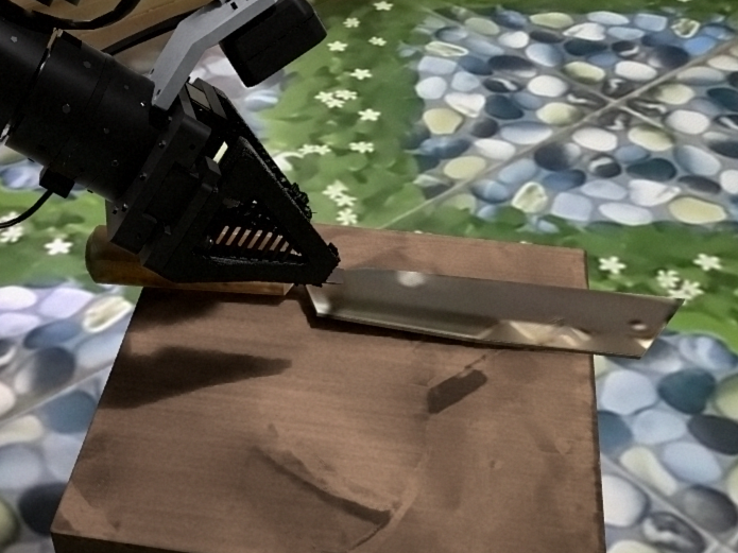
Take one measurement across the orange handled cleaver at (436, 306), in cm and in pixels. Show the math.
Real span ≈ 18.7 cm
Endpoints: (307, 293), (662, 329)
Span in pixels = √((662 − 307)² + (329 − 293)²) = 357 px
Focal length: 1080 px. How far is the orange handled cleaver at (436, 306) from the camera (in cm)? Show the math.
Depth = focal length × real span ÷ span in pixels = 1080 × 18.7 ÷ 357 = 56.6 cm
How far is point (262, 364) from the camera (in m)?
0.550
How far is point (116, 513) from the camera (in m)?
0.483
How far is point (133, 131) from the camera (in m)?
0.463
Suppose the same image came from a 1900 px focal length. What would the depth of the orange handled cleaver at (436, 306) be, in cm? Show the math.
Depth = focal length × real span ÷ span in pixels = 1900 × 18.7 ÷ 357 = 99.5 cm
